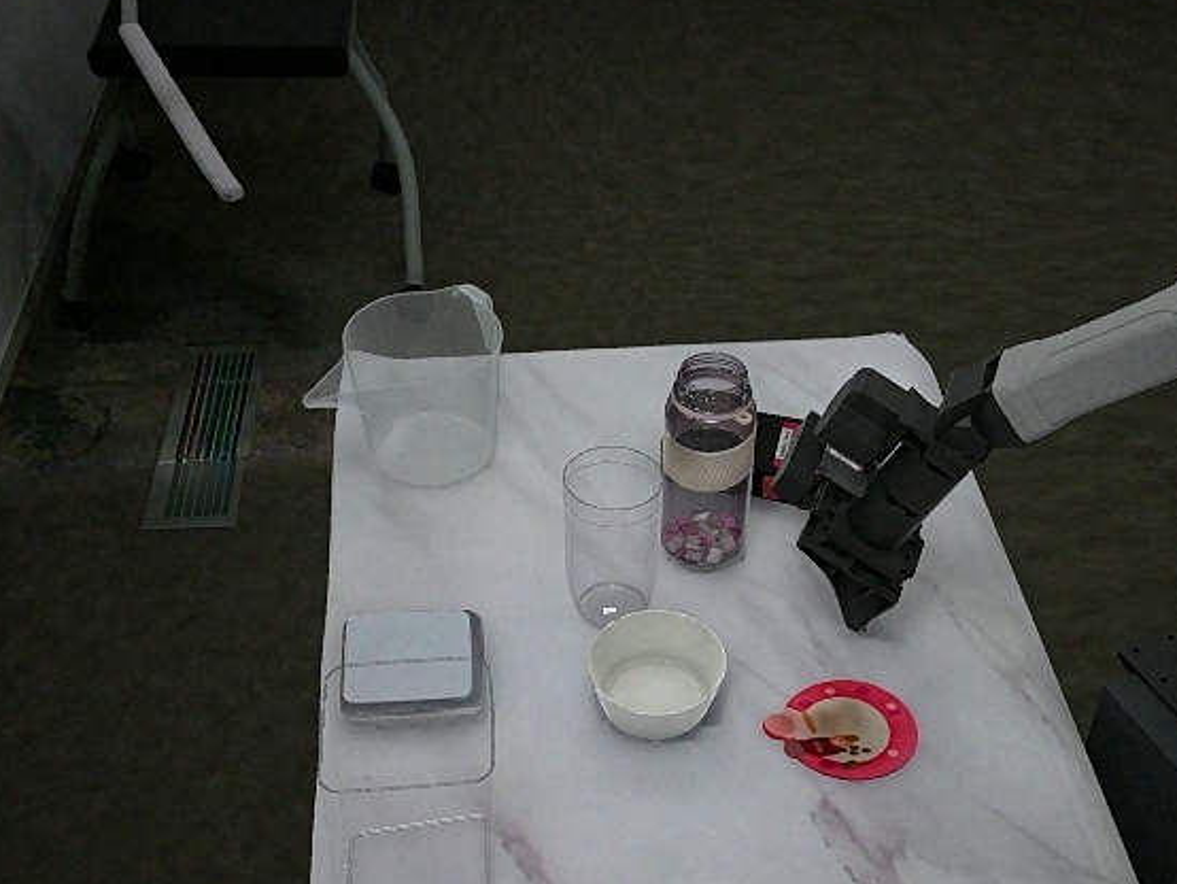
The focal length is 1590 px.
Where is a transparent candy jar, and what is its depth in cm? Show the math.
Pixel: (695, 504)
Edge pixels: (706, 567), (711, 351)
Size in the image = √((711 − 706)² + (567 − 351)²) = 216 px
Physical size ≈ 20.3 cm
Distance = focal length × physical size ÷ size in the image = 1590 × 20.3 ÷ 216 = 149.4 cm
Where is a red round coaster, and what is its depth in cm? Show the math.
Pixel: (848, 712)
Edge pixels: (762, 729), (917, 729)
Size in the image = 917 − 762 = 155 px
Physical size ≈ 13.2 cm
Distance = focal length × physical size ÷ size in the image = 1590 × 13.2 ÷ 155 = 135.4 cm
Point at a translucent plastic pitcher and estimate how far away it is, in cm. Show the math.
Pixel: (419, 419)
Edge pixels: (395, 479), (407, 293)
Size in the image = √((407 − 395)² + (479 − 293)²) = 186 px
Physical size ≈ 18.4 cm
Distance = focal length × physical size ÷ size in the image = 1590 × 18.4 ÷ 186 = 157.3 cm
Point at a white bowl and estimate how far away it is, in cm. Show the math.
Pixel: (661, 698)
Edge pixels: (599, 701), (720, 640)
Size in the image = √((720 − 599)² + (701 − 640)²) = 136 px
Physical size ≈ 11.7 cm
Distance = focal length × physical size ÷ size in the image = 1590 × 11.7 ÷ 136 = 136.8 cm
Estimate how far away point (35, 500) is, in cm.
257.2
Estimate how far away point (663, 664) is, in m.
1.39
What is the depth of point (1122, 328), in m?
1.17
